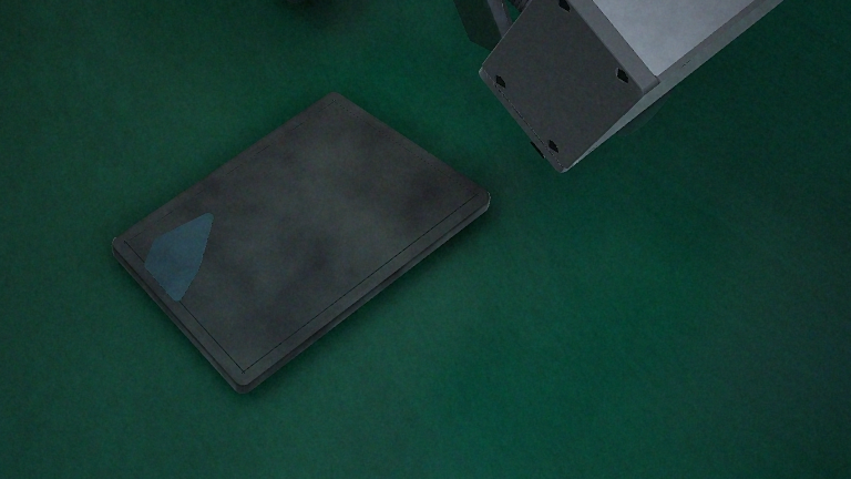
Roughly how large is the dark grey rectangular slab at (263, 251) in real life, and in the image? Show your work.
Real size: about 11.8 cm
Endpoints: (173, 321), (409, 140)
Size in the image = sqrt((409 - 173)^2 + (321 - 140)^2) = 297 px
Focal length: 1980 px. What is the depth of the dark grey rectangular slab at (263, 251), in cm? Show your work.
Distance = focal length * real size / size in the image = 1980 * 11.8 / 297 = 78.7 cm
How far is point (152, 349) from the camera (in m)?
0.74
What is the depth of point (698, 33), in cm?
57.2
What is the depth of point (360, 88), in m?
0.80
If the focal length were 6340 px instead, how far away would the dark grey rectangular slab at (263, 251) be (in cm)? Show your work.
Distance = focal length * real size / size in the image = 6340 * 11.8 / 297 = 251.9 cm
